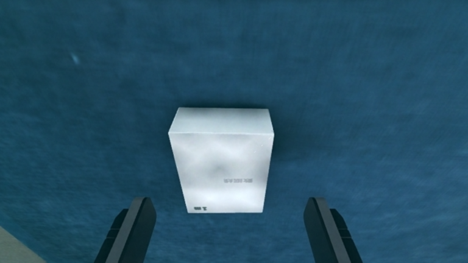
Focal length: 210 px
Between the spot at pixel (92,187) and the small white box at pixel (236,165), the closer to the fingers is the small white box.
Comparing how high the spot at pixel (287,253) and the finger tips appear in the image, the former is lower.
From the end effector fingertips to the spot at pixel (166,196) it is 8.8 cm.
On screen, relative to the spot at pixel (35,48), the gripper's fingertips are lower.
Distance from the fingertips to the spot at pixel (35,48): 12.9 cm.
